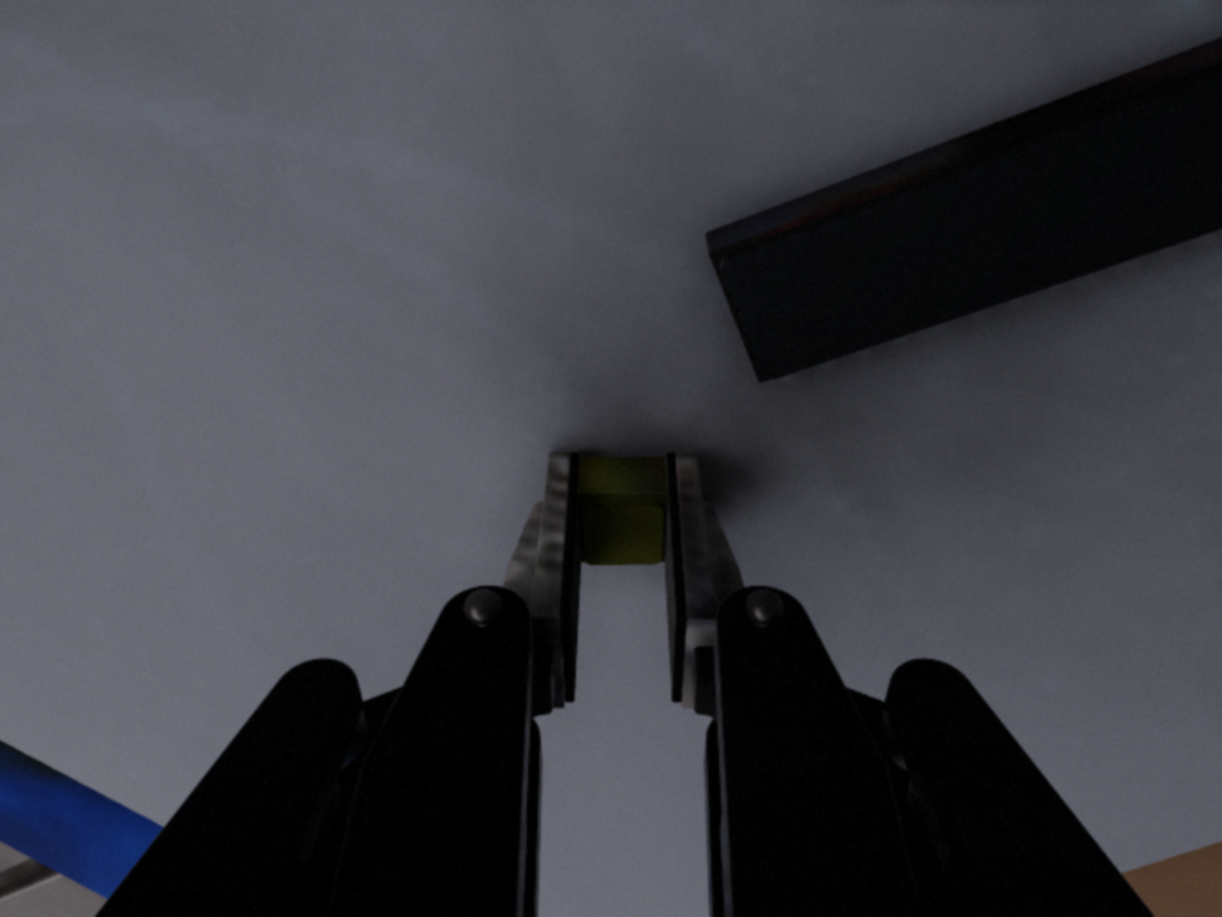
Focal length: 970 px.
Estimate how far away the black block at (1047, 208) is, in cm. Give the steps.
Physical size ≈ 2.4 cm
Edges: (1013, 116), (1074, 278)
Apparent size = √((1074 - 1013)² + (278 - 116)²) = 173 px
Distance = focal length · physical size / apparent size = 970 · 2.4 / 173 = 13.5 cm
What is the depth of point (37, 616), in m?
0.190
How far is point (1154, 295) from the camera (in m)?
0.146
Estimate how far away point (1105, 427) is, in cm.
16.2
